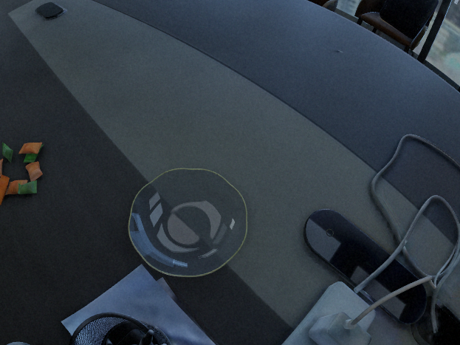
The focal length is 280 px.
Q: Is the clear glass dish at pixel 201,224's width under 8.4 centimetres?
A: no
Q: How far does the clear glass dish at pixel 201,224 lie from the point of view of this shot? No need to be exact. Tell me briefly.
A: The camera is 37 centimetres from the clear glass dish at pixel 201,224.
